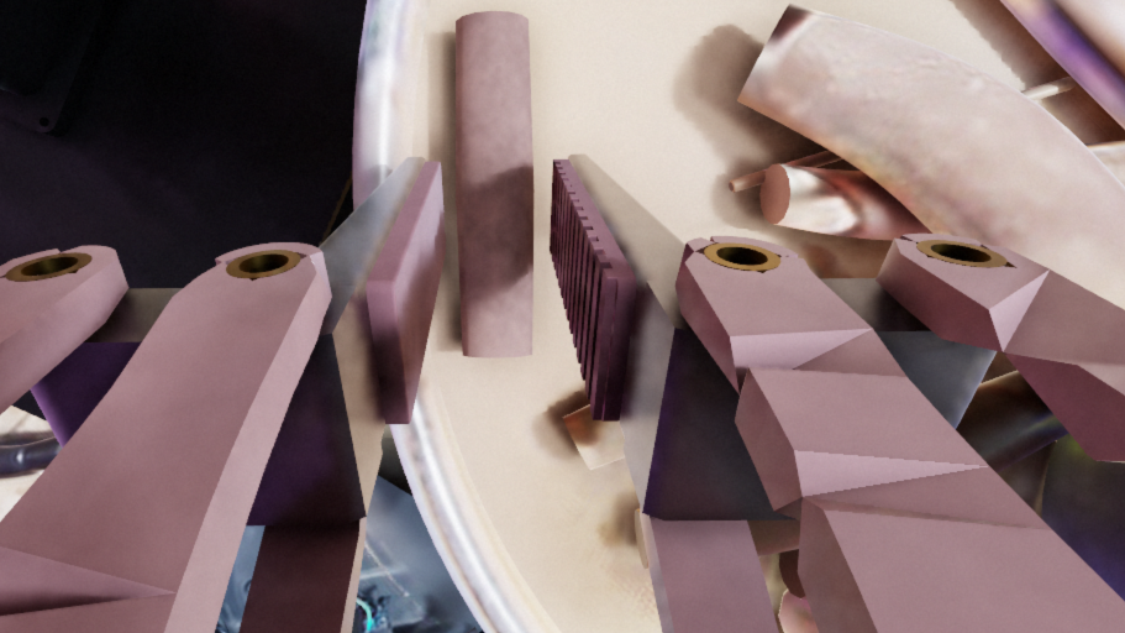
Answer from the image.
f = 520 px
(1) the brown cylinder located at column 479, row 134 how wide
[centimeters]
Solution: I'd put it at 1.7 cm.
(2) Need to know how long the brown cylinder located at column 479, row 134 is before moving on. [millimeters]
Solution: Looks like 74 mm.
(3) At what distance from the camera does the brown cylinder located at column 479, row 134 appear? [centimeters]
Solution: Close to 11.2 cm.
